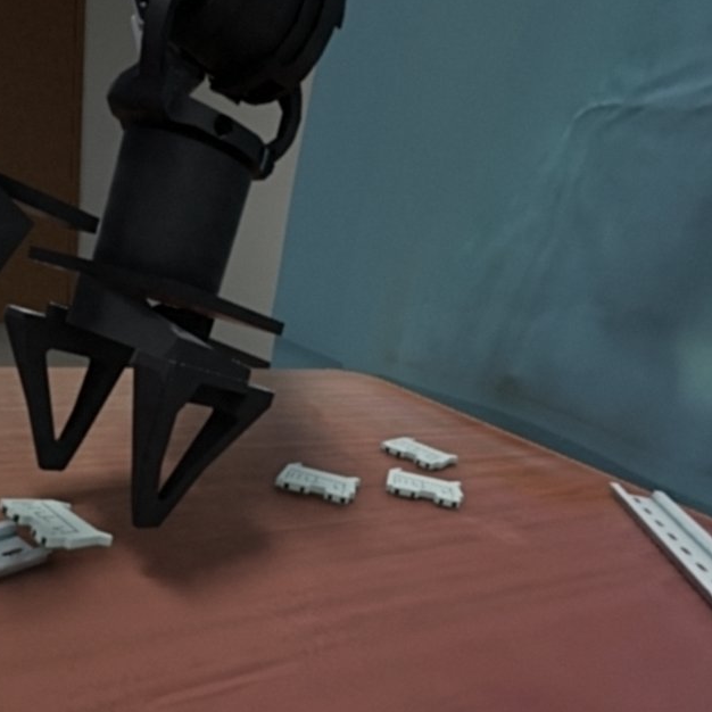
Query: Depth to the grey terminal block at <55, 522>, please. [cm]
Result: 25.6 cm.
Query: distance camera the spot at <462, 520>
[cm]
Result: 39.0 cm.
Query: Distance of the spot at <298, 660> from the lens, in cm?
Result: 22.2 cm.
